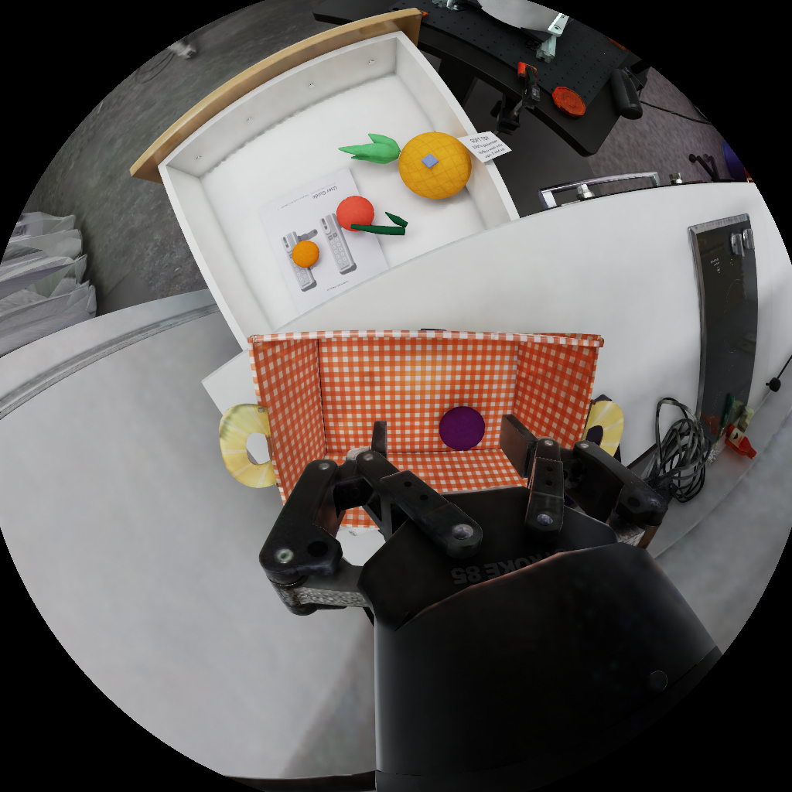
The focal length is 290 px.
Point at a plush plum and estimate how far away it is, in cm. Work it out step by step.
Position in the image: (454, 426)
Edges: (439, 428), (484, 428)
Span in pixels = 484 - 439 = 45 px
Real span ≈ 4.7 cm
Depth = focal length × real span / span in pixels = 290 × 4.7 / 45 = 30.3 cm
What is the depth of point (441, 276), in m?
0.252
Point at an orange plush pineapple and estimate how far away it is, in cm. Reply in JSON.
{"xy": [435, 159], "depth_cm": 25.6}
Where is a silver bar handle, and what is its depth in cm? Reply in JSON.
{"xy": [546, 199], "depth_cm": 44.1}
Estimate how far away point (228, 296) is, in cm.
32.6
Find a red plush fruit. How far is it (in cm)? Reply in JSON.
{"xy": [347, 211], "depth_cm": 31.3}
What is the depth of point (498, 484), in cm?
28.2
